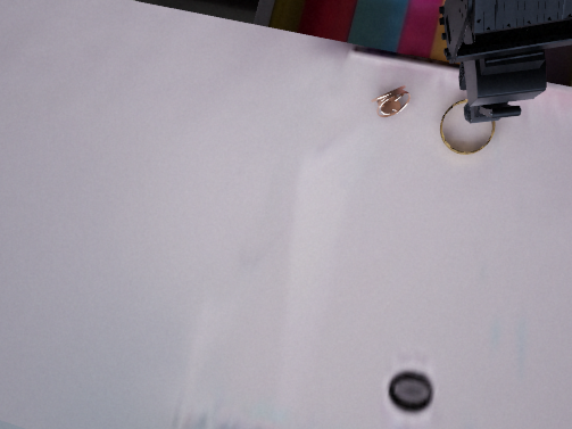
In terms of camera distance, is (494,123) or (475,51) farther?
(494,123)

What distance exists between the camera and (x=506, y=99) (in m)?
0.428

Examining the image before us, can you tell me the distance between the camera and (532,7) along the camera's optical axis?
12.03 inches

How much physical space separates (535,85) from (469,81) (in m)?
0.055

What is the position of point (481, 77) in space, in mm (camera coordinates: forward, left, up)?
(405, -154, 108)

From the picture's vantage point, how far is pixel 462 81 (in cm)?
53.4

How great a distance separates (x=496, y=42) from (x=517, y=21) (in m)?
0.078

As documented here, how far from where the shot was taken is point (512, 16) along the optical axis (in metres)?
0.309

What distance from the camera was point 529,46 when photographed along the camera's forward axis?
0.372 metres

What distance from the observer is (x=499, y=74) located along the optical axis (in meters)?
0.403

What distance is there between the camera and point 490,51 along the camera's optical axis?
1.234 ft

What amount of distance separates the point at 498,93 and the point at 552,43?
52 millimetres

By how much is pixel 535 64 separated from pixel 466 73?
2.51 inches

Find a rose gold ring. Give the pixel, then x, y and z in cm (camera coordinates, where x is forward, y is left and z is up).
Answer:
[384, 99], at (58.2, -11.1, 12.9)

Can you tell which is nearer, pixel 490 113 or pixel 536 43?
pixel 536 43

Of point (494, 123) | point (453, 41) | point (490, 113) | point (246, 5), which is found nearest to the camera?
point (453, 41)

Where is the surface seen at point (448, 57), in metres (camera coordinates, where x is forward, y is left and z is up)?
(0.381, -0.120, 0.117)

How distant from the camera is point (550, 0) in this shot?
303 mm
